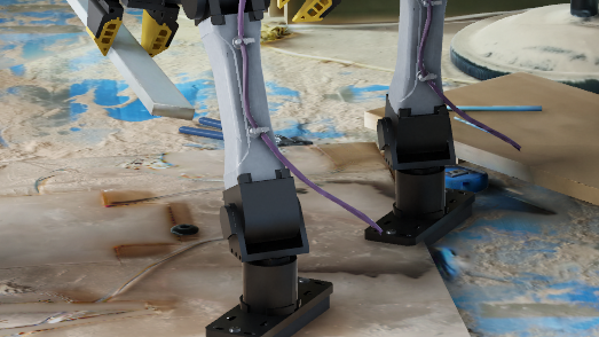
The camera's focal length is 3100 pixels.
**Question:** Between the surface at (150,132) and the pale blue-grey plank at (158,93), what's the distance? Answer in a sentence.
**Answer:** It comes to 0.66m.

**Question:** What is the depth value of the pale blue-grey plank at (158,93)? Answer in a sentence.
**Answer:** The pale blue-grey plank at (158,93) sits about 3.68m away.

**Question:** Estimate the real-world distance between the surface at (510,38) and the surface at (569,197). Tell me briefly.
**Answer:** Just about 0.63m.

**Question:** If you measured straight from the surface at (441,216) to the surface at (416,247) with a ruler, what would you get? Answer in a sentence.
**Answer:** I'd say 0.09m.

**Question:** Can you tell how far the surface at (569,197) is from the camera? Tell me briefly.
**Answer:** Roughly 4.04m.

